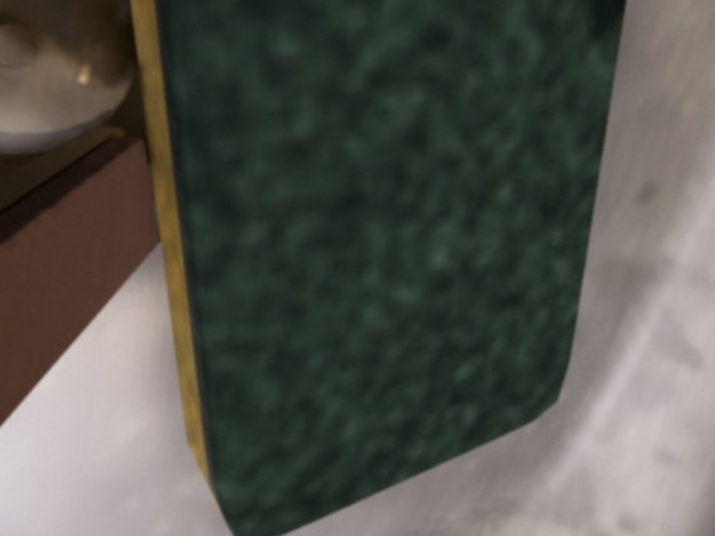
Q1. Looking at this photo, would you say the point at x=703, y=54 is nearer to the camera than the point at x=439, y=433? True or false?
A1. False

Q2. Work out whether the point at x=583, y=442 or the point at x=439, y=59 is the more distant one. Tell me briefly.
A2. Farther: the point at x=583, y=442

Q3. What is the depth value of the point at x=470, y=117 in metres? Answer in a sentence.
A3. The point at x=470, y=117 sits about 0.10m away.

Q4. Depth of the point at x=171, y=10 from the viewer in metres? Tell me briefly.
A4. 0.08m or so.

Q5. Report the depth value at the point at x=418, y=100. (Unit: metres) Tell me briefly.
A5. Around 0.10m.

